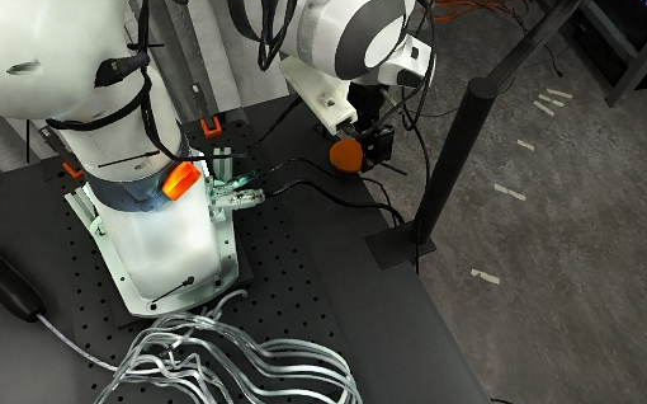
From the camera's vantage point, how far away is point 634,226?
1.72 metres

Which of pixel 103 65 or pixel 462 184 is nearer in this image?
pixel 103 65

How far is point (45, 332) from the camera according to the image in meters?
0.58

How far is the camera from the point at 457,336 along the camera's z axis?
4.794 feet

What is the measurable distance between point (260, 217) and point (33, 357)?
33.0 cm

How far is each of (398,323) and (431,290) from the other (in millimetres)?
993

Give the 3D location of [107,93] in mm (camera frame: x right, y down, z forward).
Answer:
(-172, -86, 364)

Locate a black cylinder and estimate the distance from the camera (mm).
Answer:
(3, 273), 582 mm

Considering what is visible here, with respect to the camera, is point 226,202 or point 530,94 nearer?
point 226,202

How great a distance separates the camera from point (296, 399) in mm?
533

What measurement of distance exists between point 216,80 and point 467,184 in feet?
3.54

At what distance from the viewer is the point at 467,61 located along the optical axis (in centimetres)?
219.8

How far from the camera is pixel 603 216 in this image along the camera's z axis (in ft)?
5.70

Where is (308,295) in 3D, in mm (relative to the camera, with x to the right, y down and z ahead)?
(-19, 123, 605)

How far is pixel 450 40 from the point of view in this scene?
2284 millimetres

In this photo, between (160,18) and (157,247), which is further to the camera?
(160,18)

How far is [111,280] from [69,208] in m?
0.16

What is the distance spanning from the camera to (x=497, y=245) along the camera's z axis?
164.8 centimetres
